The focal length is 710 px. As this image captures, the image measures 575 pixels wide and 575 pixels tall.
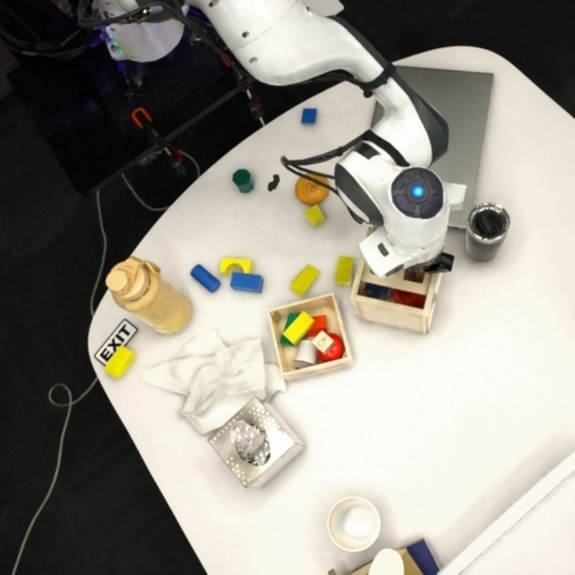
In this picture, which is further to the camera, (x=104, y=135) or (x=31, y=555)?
(x=31, y=555)

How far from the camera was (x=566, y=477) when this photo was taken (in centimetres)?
111.5

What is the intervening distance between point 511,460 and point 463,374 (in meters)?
0.17

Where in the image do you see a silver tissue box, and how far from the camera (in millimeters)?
[268, 445], 1203 millimeters

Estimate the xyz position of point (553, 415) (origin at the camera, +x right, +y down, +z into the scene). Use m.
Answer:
(0.474, 0.229, 1.257)

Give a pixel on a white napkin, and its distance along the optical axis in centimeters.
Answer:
[204, 409], 128.5 centimeters

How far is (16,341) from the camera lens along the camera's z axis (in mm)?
2268

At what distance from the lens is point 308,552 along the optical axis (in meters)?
1.27

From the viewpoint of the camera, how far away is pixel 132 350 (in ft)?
4.72

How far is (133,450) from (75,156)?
1002 mm

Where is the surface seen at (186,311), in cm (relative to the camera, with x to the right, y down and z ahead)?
(-20.1, 4.8, 139.4)

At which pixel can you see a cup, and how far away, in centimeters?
(348, 521), 126.3 centimeters

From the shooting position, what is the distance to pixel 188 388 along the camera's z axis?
4.551ft

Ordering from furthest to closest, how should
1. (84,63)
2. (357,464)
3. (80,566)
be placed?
(80,566), (84,63), (357,464)

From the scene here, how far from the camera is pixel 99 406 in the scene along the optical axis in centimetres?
215.4

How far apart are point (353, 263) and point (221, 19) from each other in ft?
2.14

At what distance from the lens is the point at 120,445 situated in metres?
2.11

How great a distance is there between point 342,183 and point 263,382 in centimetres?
45.6

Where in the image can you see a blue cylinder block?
(211, 283)

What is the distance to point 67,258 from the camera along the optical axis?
231.9 centimetres

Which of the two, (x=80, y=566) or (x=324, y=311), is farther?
(x=80, y=566)
